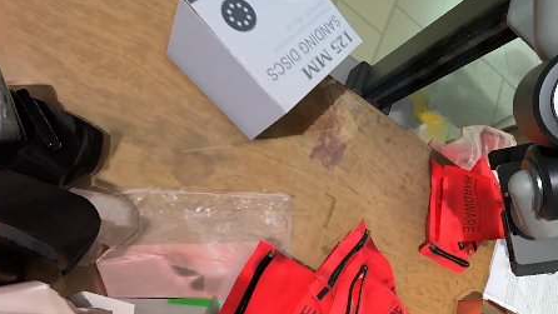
(1) Camera distance of the clear plastic bag near (185, 230)? Answer in cm. Round it.
Solution: About 49 cm.
(2) Camera distance of pixel (290, 16)? Answer in cm. Round it.
Solution: About 46 cm.
(3) Camera distance of pixel (368, 247)? Answer in cm. Round it.
Solution: About 51 cm.
(4) Camera distance of the product box near (267, 33)? Answer in cm. Round it.
Solution: About 44 cm.
(5) Camera distance of pixel (89, 209)? Answer in cm. Round it.
Solution: About 39 cm.
(6) Camera distance of pixel (332, 272)? Answer in cm. Round it.
Solution: About 45 cm.
